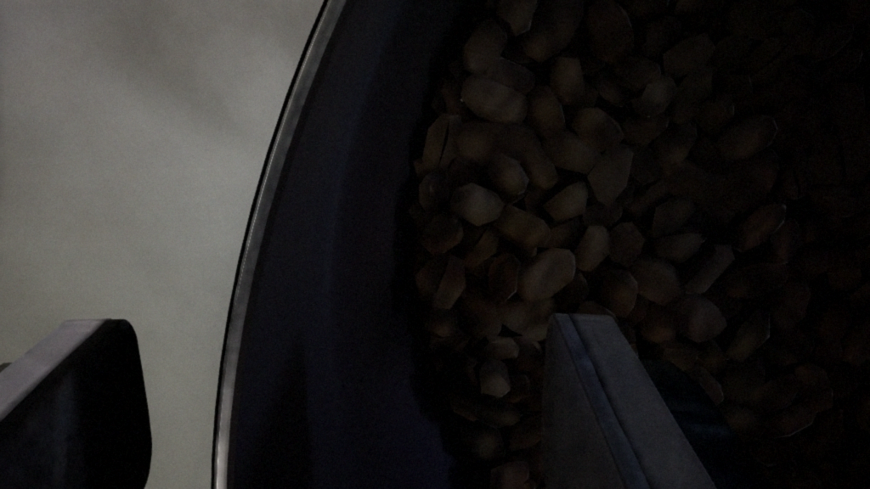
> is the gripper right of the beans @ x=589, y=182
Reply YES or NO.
NO.
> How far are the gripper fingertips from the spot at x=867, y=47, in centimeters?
About 12.5 centimeters.
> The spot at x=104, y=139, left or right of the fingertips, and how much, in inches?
Left: 2.4 inches.
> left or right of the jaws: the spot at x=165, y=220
Left.
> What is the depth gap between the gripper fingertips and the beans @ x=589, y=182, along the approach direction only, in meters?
About 0.070 meters.
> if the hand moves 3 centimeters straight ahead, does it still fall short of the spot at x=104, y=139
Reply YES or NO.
YES.
